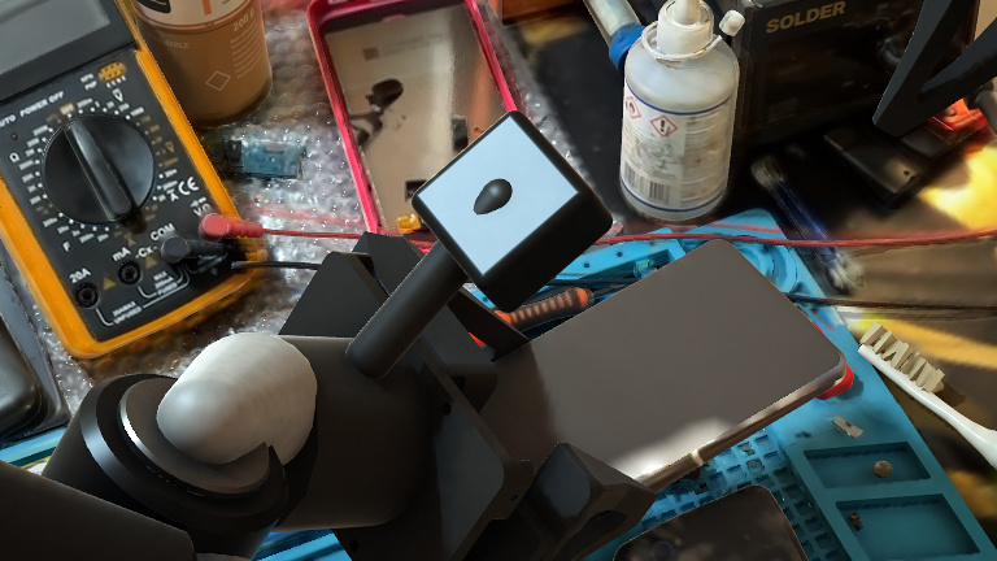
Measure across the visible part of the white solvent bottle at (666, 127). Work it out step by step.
Physical size ≈ 4.6 cm
Edge pixels: (623, 126), (733, 131)
Size in the image = √((733 - 623)² + (131 - 126)²) = 110 px
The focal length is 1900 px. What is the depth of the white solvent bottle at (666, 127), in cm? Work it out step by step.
Depth = focal length × physical size / size in the image = 1900 × 4.6 / 110 = 79.5 cm
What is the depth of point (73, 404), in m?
0.761
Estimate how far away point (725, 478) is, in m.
0.735
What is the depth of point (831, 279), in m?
0.790
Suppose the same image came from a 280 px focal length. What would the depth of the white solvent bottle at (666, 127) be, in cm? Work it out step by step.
Depth = focal length × physical size / size in the image = 280 × 4.6 / 110 = 11.7 cm
